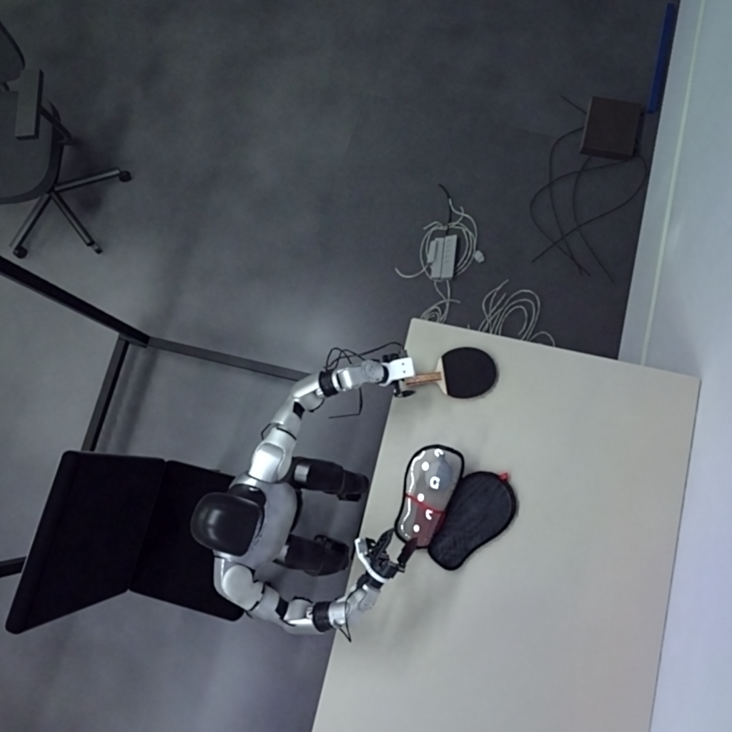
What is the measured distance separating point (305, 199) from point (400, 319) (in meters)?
0.72

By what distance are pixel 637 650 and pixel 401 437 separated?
0.79 m

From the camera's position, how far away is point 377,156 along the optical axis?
8.562 feet

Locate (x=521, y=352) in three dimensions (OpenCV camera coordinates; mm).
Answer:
(436, -37, 1610)

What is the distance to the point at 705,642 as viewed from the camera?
1256 millimetres

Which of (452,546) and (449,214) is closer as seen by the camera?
(452,546)

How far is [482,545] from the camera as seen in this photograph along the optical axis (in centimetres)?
151.4

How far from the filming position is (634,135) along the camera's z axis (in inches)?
96.94

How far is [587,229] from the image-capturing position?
96.89 inches

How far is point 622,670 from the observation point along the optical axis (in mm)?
1435

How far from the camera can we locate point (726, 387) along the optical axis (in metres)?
1.42

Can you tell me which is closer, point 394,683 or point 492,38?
point 394,683

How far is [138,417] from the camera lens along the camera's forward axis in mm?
2468

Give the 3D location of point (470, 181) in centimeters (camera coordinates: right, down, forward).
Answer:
(46.2, -82.1, 254.9)

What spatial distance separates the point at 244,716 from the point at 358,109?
2.61 m

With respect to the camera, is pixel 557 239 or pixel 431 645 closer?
pixel 431 645

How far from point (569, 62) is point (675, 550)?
2.19 metres
